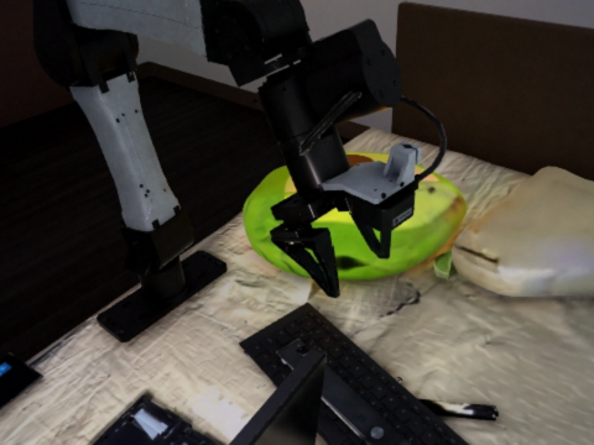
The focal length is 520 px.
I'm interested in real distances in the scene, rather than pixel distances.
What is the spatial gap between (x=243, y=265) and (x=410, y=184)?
463mm

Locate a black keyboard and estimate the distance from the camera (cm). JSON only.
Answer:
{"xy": [411, 427], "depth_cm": 59.0}

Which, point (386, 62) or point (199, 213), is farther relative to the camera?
point (199, 213)

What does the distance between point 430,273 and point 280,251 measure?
9.45 inches

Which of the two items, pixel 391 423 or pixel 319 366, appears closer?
pixel 319 366

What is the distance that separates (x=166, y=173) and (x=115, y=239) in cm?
43.5

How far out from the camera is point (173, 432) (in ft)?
1.960

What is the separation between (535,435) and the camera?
578mm

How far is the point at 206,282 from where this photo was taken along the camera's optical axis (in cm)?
81.7

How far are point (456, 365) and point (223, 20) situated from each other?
0.501 meters

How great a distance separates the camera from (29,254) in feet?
5.634

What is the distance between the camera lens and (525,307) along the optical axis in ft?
2.430

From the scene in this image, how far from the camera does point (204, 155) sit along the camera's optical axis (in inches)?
87.28

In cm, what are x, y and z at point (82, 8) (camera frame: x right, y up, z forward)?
(-21.3, 21.3, 52.7)

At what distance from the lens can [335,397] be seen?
62.7 centimetres

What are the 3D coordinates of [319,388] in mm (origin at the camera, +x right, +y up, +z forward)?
(17, -121, 375)

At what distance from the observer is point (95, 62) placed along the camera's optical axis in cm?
58.1

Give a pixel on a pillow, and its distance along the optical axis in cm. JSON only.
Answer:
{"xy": [563, 209], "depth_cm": 80.7}

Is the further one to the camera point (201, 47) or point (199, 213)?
point (199, 213)
